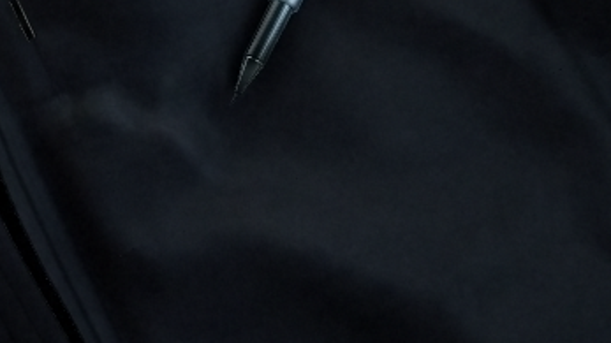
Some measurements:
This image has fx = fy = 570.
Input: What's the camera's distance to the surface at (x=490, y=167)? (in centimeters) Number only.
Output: 18.0
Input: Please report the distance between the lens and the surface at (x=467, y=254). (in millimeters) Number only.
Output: 167
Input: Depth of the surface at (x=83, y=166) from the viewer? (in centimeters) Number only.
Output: 15.3
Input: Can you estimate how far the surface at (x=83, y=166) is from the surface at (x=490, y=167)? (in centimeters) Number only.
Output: 11.7
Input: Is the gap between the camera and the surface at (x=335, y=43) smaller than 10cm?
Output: No.
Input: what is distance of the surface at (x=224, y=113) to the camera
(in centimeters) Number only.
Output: 17.2
